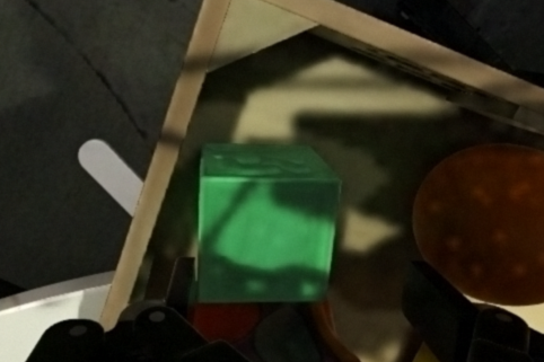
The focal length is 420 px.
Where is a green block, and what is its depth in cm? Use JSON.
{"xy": [253, 249], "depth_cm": 16.7}
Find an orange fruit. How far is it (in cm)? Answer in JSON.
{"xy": [472, 206], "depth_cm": 16.7}
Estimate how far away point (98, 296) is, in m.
0.233
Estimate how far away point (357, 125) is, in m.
0.207
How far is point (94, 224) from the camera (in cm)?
101.0
